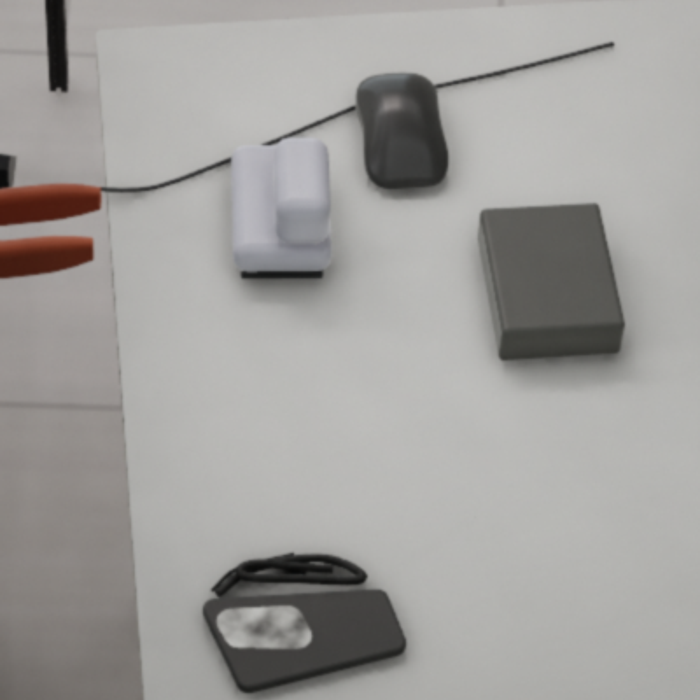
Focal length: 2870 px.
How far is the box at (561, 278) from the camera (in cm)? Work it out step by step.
True span ~ 9.3 cm
Endpoints: (486, 291), (612, 270)
Apparent span = sqrt((612 - 486)**2 + (291 - 270)**2) = 128 px
Depth = focal length * true span / apparent span = 2870 * 9.3 / 128 = 208.5 cm
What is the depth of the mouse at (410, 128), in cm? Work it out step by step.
True span ~ 6.0 cm
Endpoints: (362, 136), (440, 124)
Apparent span = sqrt((440 - 362)**2 + (136 - 124)**2) = 79 px
Depth = focal length * true span / apparent span = 2870 * 6.0 / 79 = 218.0 cm
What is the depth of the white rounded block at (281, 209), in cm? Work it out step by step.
True span ~ 10.0 cm
Endpoints: (279, 141), (283, 277)
Apparent span = sqrt((283 - 279)**2 + (277 - 141)**2) = 136 px
Depth = focal length * true span / apparent span = 2870 * 10.0 / 136 = 211.0 cm
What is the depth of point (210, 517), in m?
1.95
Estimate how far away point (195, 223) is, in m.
2.13
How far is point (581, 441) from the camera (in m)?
2.03
